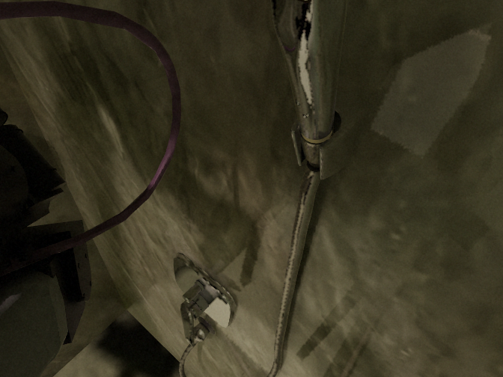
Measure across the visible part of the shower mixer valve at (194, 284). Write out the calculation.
Actual size ~ 16.2 cm
Edge pixels: (173, 266), (233, 317)
Apparent size = sqrt((233 - 173)**2 + (317 - 266)**2) = 79 px
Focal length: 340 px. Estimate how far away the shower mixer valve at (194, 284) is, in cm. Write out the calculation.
Distance from the camera = focal length * actual size / apparent size = 340 * 16.2 / 79 = 69.7 cm
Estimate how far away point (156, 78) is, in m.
0.376
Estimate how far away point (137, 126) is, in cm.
47.1
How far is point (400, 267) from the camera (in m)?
0.303
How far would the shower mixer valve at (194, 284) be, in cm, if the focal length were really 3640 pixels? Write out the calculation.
Distance from the camera = focal length * actual size / apparent size = 3640 * 16.2 / 79 = 746.4 cm
